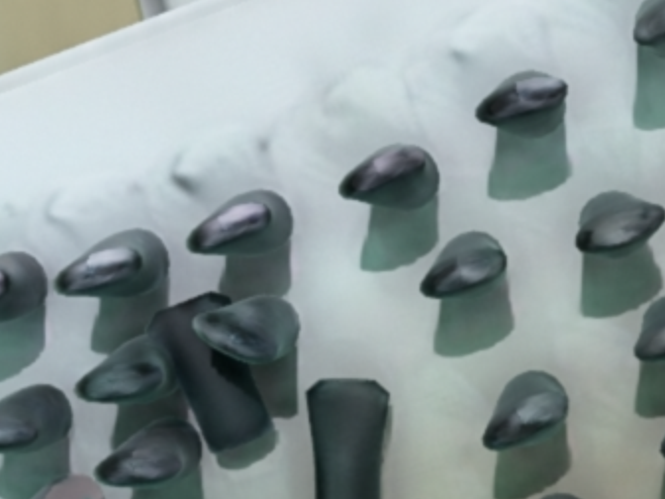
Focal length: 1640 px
In camera coordinates, pixel column 369, row 195 has a depth of twenty-four centimetres.
The straight-line distance between pixel column 369, row 195 and pixel column 107, row 149 is five centimetres.
Pixel column 456, row 244 appears at a camera distance of twenty-five centimetres.
In this image, the depth of pixel column 602, row 127 is roughly twenty-six centimetres.
The camera sees pixel column 107, row 149 at a depth of twenty-seven centimetres.
The camera is separated from pixel column 254, row 317 by twenty-five centimetres.
